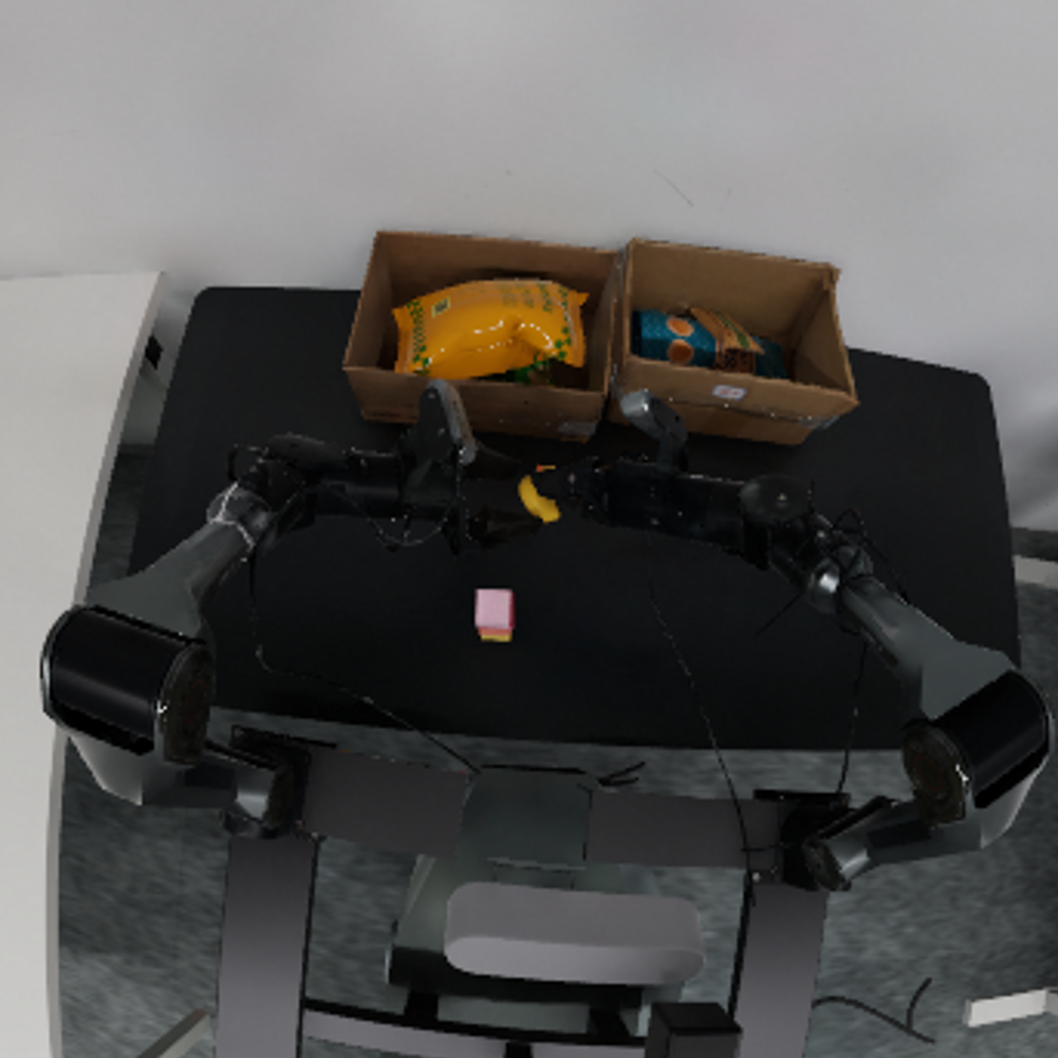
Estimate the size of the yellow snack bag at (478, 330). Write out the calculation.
Physical size: about 21.4 cm
Endpoints: (400, 330), (582, 330)
Apparent size = 582 - 400 = 182 px
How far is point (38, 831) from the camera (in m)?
0.725
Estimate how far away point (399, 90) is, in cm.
65.8
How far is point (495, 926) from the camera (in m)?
0.219
